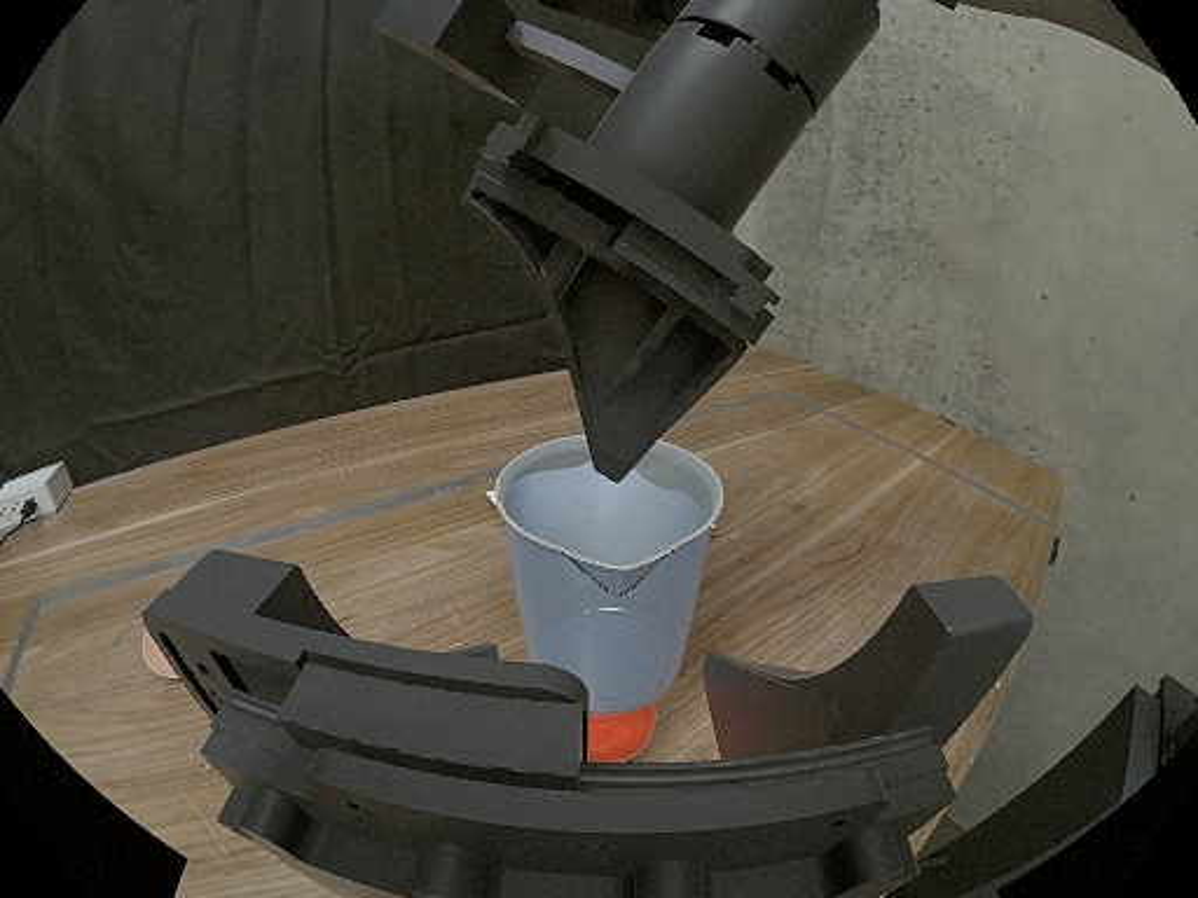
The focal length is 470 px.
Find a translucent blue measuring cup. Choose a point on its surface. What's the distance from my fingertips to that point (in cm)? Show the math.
Where the fingertips would meet: at (601, 659), depth ≈ 15.2 cm
Translucent blue measuring cup: at (572, 583), depth ≈ 13.2 cm
Forward = object depth - fingertip depth = 13.2 - 15.2 = -2.0 cm
Right of the fingertips ≈ -0.9 cm
Down from the fingertips ≈ -3.4 cm
Distance = √(forward² + right² + down²) = √((-2.0)² + (-0.9)² + (-3.4)²) = 4.0 cm
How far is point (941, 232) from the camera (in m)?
0.588
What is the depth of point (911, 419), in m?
0.662
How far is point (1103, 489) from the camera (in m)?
0.429
